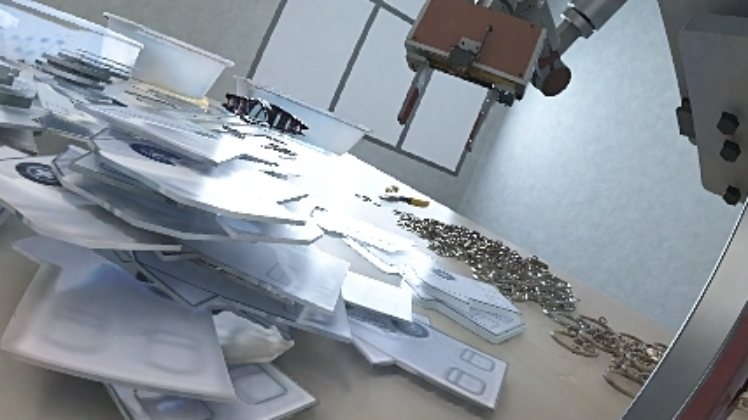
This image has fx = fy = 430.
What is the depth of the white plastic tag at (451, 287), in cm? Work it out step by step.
Physical span ≈ 5.8 cm
Endpoints: (399, 267), (523, 315)
Apparent span = √((523 − 399)² + (315 − 267)²) = 133 px
Distance = focal length × physical span ÷ apparent span = 430 × 5.8 ÷ 133 = 18.8 cm
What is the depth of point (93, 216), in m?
0.06
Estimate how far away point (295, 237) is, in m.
0.07
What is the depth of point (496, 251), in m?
0.32
